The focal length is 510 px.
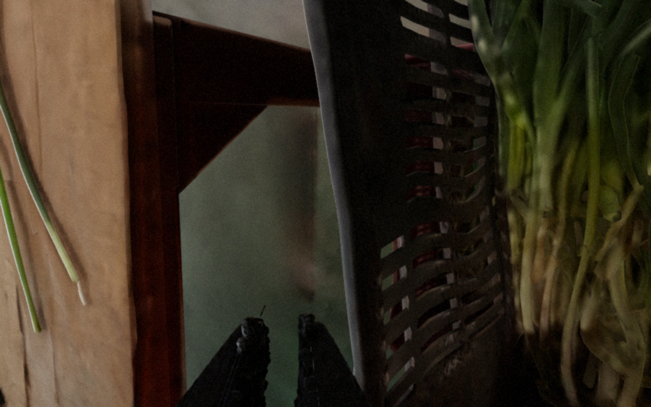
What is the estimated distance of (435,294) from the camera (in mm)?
309

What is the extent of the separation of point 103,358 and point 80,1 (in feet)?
1.147

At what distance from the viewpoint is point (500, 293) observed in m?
0.391

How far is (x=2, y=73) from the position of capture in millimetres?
581

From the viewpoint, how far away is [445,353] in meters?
0.328

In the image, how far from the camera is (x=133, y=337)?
1.587ft

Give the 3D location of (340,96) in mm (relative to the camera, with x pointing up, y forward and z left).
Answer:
(49, 230, -7)

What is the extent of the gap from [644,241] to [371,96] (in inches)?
9.28

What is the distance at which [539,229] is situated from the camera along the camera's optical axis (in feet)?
1.186

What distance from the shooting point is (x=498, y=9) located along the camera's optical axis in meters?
0.351

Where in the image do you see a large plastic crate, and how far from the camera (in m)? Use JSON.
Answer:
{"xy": [367, 156], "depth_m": 0.241}

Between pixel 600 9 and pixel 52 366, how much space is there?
63.2 centimetres

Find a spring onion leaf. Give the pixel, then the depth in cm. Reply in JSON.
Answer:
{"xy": [19, 262], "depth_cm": 57.2}

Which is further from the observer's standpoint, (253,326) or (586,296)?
(586,296)

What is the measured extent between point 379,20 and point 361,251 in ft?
0.392

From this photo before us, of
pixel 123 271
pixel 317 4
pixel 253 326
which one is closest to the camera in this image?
pixel 253 326

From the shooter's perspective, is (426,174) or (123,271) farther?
(123,271)

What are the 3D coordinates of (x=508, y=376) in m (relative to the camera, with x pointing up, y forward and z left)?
(-0.126, 0.371, -0.134)

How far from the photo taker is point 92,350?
531mm
